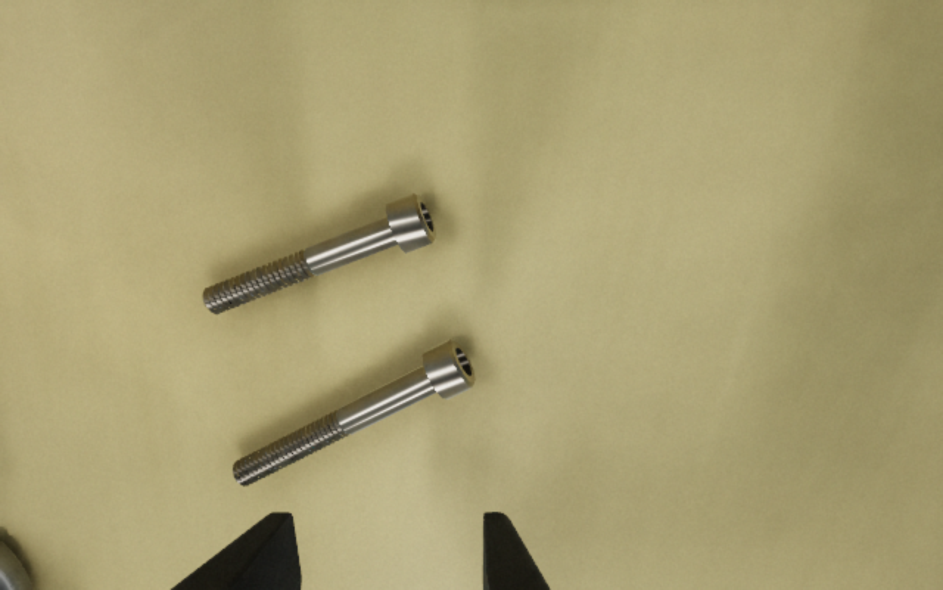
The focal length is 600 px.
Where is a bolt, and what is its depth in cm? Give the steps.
Location: (358, 244)
Edges: (204, 305), (430, 215)
Apparent size = √((430 − 204)² + (305 − 215)²) = 243 px
Physical size ≈ 4.0 cm
Depth = focal length × physical size ÷ apparent size = 600 × 4.0 ÷ 243 = 9.9 cm
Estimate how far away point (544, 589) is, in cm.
6.1
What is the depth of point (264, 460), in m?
0.111
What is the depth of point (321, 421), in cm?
11.0
